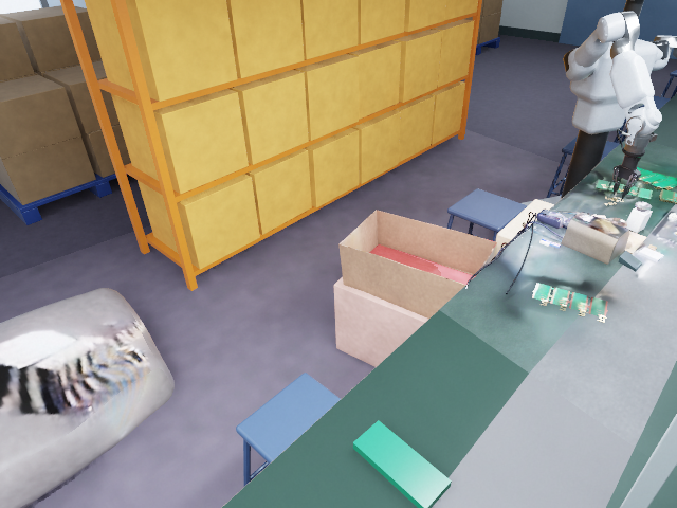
depth at the point at x=379, y=225	2.23m
farther from lens, the green circuit board panel at pixel x=601, y=308 or the white bottle at pixel x=634, y=220	the white bottle
depth at the brown box at pixel x=585, y=229	1.57m
camera-to-point at x=646, y=452 distance	1.03m
sensor-to-point at x=510, y=384 distance	1.18m
the point at x=662, y=191 z distance from camera	1.90m
range the brown box at pixel x=585, y=229 to the point at x=376, y=252	0.91m
